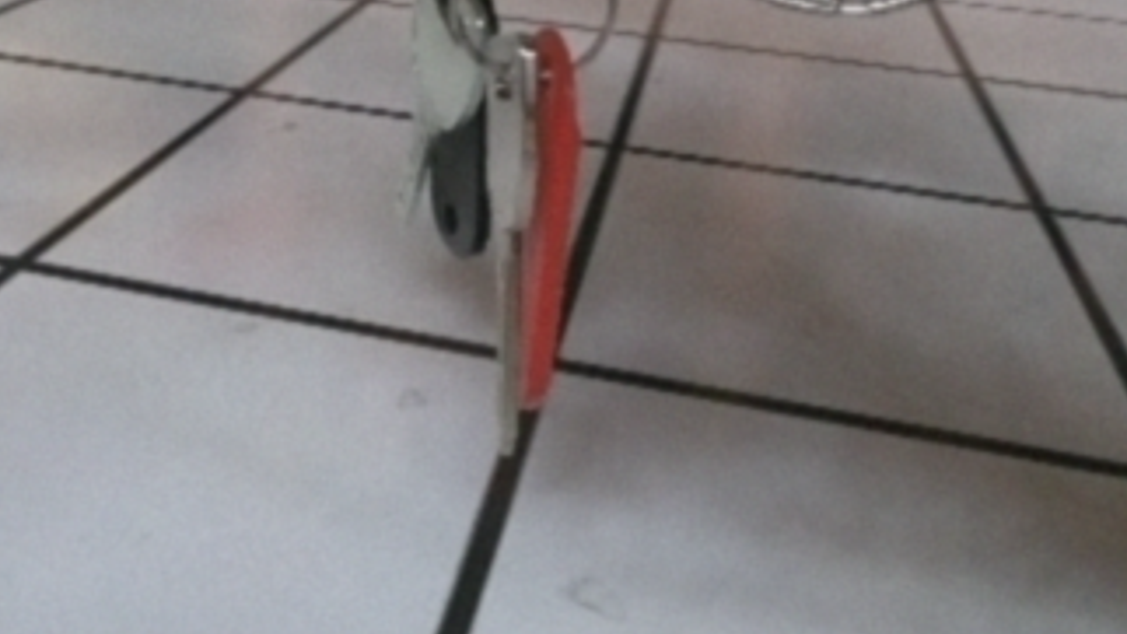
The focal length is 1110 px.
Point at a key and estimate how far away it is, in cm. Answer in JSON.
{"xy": [516, 113], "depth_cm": 12.8}
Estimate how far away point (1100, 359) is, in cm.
20.0
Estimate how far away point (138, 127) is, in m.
0.270
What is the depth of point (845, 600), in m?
0.142
